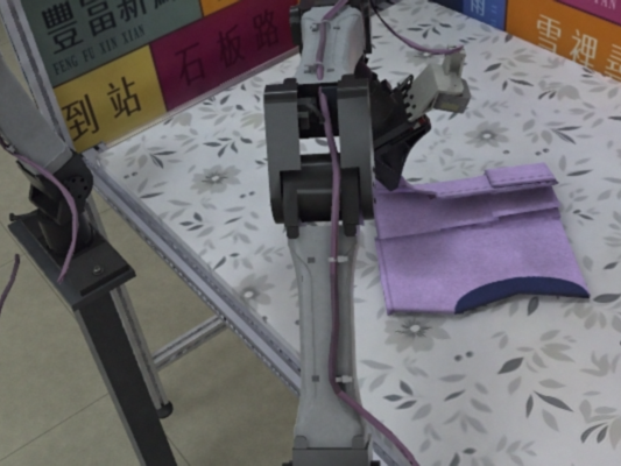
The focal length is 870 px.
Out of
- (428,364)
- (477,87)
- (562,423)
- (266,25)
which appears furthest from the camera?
(266,25)

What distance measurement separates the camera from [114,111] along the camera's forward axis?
4.907 feet

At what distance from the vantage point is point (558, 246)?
111.6 cm

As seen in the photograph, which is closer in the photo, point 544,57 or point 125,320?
point 544,57

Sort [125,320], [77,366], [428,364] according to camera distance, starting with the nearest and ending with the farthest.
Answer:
[428,364]
[125,320]
[77,366]

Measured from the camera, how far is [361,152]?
75.0cm

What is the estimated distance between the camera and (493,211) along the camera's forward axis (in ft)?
3.789

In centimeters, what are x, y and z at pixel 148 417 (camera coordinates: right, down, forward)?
(-27.8, 31.7, 149.0)

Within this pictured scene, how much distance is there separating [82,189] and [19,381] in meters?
1.061

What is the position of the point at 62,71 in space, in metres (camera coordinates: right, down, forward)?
(-0.401, -0.261, 1.397)

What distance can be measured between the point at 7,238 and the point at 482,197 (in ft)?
5.510

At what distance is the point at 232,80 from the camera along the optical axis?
1614 millimetres

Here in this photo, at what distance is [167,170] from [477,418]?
641mm

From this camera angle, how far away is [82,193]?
1.160 meters

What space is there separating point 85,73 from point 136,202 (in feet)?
0.843

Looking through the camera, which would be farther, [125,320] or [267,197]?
[125,320]

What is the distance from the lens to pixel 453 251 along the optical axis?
113.2 centimetres

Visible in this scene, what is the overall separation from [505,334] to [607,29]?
58.4 centimetres

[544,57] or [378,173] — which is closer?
[378,173]

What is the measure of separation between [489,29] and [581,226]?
0.525m

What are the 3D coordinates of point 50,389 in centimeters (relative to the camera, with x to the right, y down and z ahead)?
(-60.8, 36.7, 202.5)

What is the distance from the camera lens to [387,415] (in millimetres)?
969

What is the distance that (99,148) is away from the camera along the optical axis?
1463 mm
